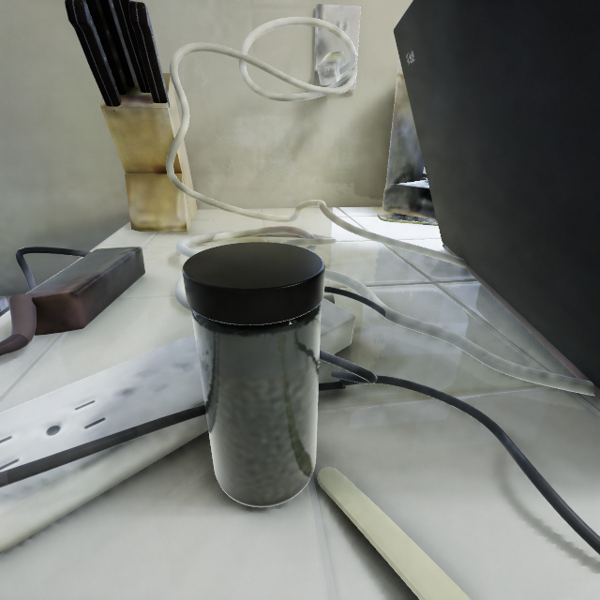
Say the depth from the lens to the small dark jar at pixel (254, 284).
Looks like 0.092 m.

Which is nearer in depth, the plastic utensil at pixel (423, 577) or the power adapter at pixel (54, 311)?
Closer: the plastic utensil

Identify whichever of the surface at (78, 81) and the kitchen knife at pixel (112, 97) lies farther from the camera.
I'd go with the surface at (78, 81).

